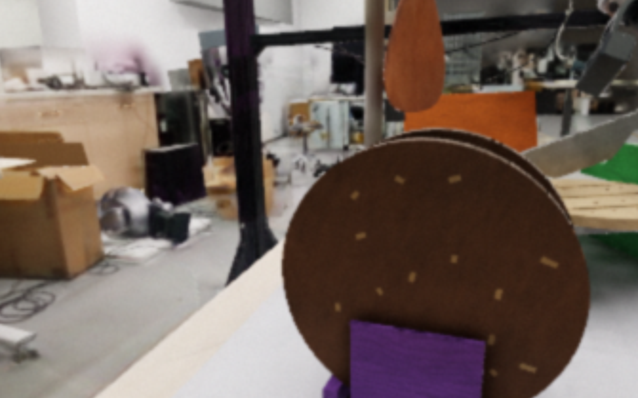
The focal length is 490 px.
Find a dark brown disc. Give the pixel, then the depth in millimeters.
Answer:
(416, 244), 277 millimeters

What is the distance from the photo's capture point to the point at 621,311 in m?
0.458

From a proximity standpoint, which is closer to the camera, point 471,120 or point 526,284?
point 526,284

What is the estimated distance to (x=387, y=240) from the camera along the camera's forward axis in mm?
283

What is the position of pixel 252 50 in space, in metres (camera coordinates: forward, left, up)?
(1.703, 0.231, 0.505)

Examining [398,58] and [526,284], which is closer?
[526,284]

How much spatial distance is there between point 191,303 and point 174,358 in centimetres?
160.4

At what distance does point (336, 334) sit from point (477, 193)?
0.123m

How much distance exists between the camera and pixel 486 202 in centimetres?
25.9

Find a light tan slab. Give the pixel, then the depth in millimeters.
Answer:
(589,195), 516 millimeters

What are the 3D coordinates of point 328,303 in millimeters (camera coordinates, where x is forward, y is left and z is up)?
(305, -6, -65)

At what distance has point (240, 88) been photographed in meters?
1.698

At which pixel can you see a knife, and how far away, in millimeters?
(600, 139), 546 millimeters

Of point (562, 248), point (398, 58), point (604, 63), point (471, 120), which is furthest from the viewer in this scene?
point (471, 120)

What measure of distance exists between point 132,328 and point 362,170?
1.710 metres

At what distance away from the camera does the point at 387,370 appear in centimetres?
29.5

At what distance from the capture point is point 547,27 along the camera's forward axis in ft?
4.658

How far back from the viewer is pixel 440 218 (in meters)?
0.269

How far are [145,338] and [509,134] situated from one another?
140.4 cm

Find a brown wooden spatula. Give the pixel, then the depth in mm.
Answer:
(414,21), 459 mm

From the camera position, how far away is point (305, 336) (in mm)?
317
